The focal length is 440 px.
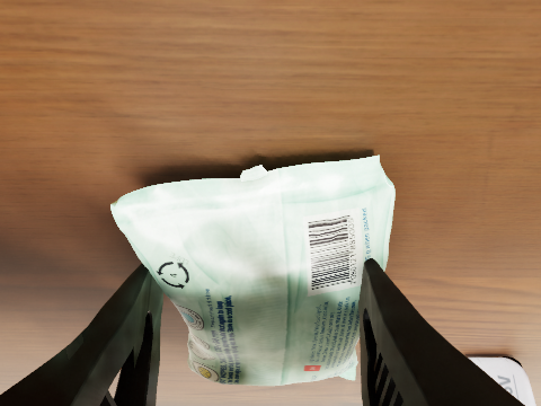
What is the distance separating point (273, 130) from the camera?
128mm

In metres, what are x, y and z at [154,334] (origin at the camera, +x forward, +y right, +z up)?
(0.130, -0.034, -0.038)

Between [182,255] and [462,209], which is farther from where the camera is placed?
[462,209]

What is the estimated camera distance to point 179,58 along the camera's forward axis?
0.354ft

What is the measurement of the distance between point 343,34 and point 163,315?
203 millimetres

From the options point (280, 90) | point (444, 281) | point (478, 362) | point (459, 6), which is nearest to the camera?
point (459, 6)

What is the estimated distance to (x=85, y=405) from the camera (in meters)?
0.084

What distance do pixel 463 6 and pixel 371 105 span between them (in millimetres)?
33

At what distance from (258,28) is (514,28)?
5.8cm

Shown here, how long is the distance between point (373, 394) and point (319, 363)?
0.146 feet

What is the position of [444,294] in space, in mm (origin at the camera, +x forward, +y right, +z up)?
(227, 90, -47)

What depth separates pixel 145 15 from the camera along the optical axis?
0.099m

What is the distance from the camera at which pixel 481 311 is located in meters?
0.246

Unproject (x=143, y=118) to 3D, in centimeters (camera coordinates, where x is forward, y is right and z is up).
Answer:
(12.5, -3.6, 2.4)

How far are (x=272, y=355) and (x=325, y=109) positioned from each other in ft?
0.289

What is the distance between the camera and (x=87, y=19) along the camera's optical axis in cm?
10.0

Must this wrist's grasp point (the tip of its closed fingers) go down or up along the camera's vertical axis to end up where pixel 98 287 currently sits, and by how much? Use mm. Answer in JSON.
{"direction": "down", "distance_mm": 21}

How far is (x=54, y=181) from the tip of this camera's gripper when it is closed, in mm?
77

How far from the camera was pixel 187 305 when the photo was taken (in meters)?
0.134

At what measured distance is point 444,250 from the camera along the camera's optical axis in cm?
18.7

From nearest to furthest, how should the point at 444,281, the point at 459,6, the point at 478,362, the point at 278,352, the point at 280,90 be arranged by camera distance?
the point at 459,6 → the point at 280,90 → the point at 278,352 → the point at 444,281 → the point at 478,362

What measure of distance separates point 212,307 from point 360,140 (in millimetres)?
66

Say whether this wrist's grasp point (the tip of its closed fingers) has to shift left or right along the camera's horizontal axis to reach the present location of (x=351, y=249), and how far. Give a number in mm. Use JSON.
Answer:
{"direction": "right", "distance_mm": 26}

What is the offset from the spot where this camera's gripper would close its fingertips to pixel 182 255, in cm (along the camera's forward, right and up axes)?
(-1.3, -2.2, 0.7)

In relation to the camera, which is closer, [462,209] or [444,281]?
[462,209]

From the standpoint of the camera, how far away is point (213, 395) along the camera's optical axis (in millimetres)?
450
